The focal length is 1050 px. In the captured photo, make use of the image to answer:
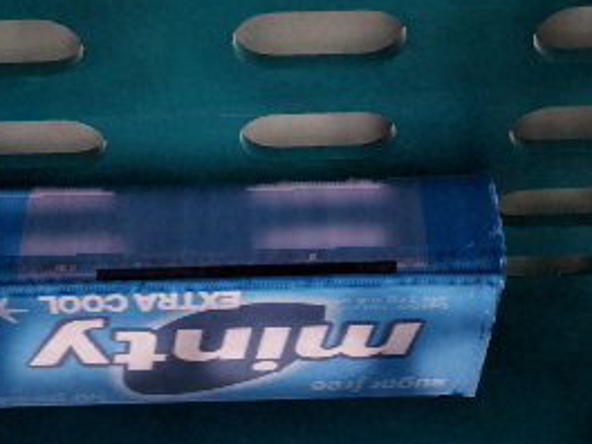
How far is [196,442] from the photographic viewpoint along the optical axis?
16.7 cm

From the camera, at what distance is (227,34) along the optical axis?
4.71 inches

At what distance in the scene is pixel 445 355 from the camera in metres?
0.149

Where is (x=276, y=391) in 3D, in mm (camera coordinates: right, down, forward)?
(-3, 25, 158)

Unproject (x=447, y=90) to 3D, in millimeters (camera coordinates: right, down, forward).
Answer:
(19, -16, 129)

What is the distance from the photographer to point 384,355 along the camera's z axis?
0.149 metres

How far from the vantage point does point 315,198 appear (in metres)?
0.137

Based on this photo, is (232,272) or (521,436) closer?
(232,272)

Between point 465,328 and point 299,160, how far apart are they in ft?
0.104

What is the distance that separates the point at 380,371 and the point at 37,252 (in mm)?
52

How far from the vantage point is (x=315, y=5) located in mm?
116

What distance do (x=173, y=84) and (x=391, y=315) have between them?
0.042 metres

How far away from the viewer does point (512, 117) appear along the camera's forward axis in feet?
0.439

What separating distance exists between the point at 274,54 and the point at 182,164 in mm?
22

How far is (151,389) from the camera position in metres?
0.156
